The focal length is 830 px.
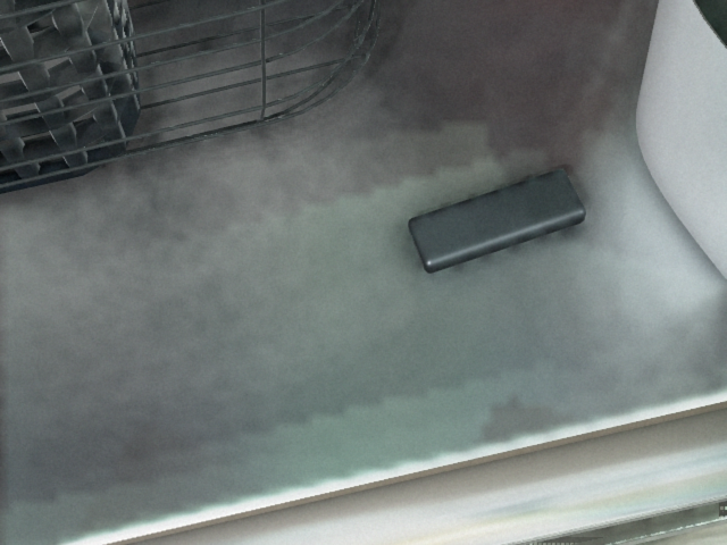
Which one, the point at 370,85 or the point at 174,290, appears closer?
the point at 174,290

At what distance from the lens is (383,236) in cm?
21.3

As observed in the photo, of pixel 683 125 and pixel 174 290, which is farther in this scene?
pixel 174 290

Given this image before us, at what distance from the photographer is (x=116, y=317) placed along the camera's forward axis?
0.210 m

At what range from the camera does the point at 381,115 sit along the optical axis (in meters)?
0.230

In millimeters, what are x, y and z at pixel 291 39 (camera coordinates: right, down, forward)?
(-22, -70, 246)

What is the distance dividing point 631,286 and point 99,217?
0.460ft

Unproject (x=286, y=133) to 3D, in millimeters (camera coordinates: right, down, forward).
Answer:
(-21, -39, 231)

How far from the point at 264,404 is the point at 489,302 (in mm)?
60

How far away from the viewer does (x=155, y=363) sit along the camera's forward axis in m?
0.203

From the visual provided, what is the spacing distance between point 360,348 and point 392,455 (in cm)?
2.7

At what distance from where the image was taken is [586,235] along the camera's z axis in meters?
0.207

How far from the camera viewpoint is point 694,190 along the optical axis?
7.59 inches

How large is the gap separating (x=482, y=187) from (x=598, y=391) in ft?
0.200

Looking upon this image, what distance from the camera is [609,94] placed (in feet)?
0.740

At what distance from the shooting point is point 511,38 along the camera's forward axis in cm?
23.8

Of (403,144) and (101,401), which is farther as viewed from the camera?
(403,144)
